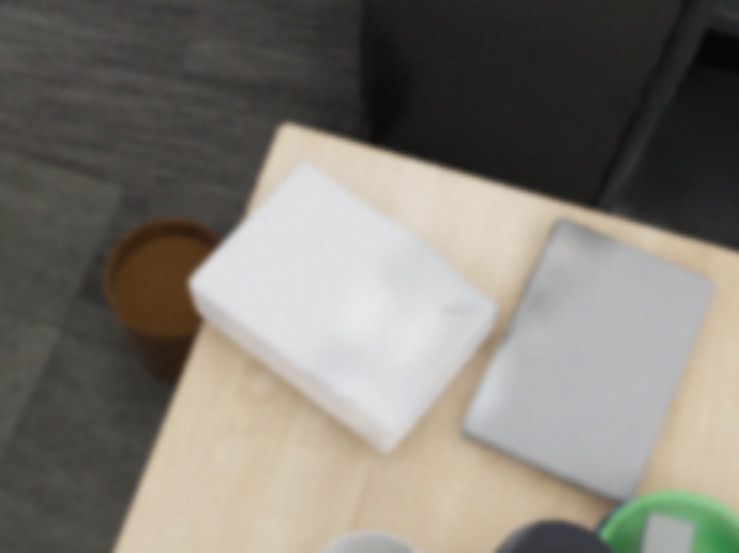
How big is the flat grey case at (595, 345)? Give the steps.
Actual span ≈ 22.1 cm
Opposite edges: (540, 475), (638, 247)
Span in pixels = √((638 − 540)² + (475 − 247)²) = 248 px
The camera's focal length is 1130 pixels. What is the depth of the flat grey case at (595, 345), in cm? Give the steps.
Depth = focal length × actual span / span in pixels = 1130 × 22.1 / 248 = 100.7 cm
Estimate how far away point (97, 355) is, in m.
1.965
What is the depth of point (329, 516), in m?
0.909
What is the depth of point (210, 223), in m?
2.071
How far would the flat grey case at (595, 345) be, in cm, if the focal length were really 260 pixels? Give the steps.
Depth = focal length × actual span / span in pixels = 260 × 22.1 / 248 = 23.2 cm
